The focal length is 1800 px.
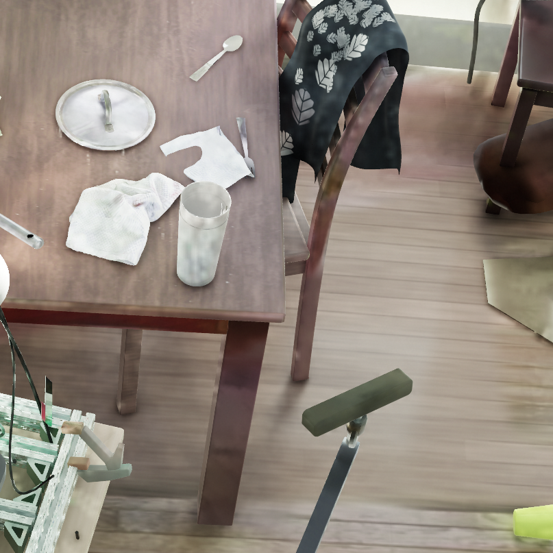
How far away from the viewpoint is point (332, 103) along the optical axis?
11.685ft

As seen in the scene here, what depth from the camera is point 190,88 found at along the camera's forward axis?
3607mm

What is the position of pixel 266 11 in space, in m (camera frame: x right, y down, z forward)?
(-0.022, -0.557, 3.782)

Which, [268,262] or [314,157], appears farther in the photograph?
[314,157]

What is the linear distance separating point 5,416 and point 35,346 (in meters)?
1.11

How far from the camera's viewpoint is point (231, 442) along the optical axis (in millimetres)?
3610

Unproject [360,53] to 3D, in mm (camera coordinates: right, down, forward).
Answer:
(163, -433, 3483)

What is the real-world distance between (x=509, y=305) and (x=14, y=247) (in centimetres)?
147.4

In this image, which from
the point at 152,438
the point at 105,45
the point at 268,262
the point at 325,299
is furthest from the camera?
the point at 325,299

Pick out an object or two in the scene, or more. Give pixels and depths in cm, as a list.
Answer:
- metal pot lid (85, 108): 352.3 cm
- white napkin (222, 162): 347.1 cm
- tall white cup (199, 203): 321.3 cm
- chair (551, 44): 427.1 cm
- white cloth (114, 226): 331.7 cm

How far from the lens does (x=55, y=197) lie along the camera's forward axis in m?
3.38

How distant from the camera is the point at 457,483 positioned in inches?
156.88

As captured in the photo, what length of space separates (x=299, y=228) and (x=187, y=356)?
0.50 m

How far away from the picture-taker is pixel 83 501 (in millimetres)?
2935

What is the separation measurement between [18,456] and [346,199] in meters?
1.74

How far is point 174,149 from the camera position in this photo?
349.2cm

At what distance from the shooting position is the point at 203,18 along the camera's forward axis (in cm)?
374.5

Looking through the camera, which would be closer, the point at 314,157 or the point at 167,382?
the point at 314,157
